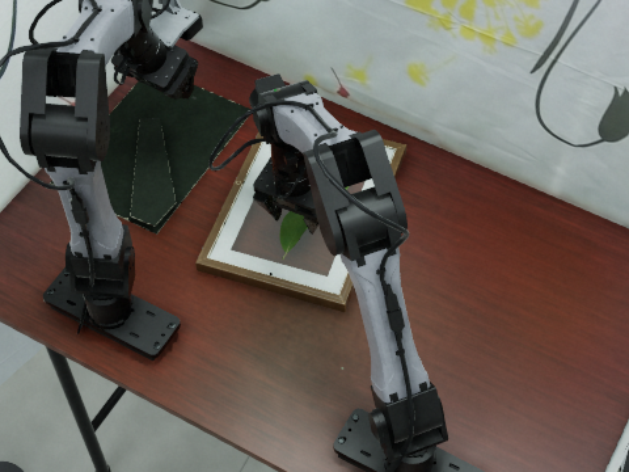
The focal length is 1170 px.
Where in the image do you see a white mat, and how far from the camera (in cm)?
(253, 264), 173.2 cm

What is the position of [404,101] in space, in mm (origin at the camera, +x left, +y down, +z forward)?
(-142, -212, 1849)

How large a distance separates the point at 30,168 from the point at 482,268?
72.1cm

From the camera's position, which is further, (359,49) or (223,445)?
(223,445)

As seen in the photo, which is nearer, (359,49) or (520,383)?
(520,383)

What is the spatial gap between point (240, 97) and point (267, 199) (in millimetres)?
303

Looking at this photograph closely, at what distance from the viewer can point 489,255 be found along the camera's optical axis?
175.9 centimetres

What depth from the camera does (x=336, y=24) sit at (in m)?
1.804

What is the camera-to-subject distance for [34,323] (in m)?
1.703

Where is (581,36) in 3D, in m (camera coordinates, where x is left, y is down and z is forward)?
(-0.360, -0.270, 1.578)

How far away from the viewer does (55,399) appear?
2.459m

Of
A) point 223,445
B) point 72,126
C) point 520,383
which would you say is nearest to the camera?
point 72,126

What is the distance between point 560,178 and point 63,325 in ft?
2.541

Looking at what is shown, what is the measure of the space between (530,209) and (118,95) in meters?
0.702

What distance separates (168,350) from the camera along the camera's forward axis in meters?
1.673

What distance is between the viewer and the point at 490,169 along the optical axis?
6.078ft

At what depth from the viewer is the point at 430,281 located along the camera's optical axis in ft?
5.689

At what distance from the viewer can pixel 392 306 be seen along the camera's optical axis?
1.378 meters
